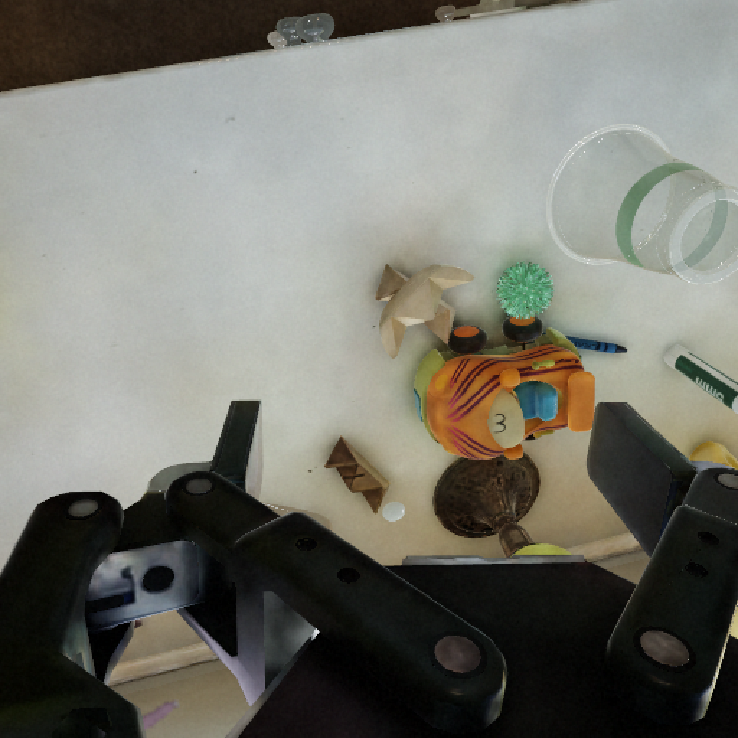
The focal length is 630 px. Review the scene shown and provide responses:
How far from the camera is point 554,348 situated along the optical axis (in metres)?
0.451

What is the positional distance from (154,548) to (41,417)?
0.377 metres

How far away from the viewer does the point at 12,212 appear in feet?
1.227

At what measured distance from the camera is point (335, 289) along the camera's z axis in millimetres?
434

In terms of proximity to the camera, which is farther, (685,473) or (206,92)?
(206,92)

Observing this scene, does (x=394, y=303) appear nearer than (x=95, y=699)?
No

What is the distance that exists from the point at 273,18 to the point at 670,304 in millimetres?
927

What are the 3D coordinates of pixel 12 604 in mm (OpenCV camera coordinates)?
(-47, 31, 84)

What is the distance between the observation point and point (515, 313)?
1.446 feet

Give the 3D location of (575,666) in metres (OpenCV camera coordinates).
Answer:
(0.027, 0.038, 0.081)

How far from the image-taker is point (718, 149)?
443 millimetres

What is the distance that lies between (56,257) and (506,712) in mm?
393

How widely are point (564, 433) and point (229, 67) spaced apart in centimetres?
37.1

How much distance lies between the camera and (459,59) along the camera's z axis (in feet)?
1.261

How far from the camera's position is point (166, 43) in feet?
3.591

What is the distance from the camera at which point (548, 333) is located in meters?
0.465

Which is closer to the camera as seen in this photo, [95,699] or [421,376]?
[95,699]
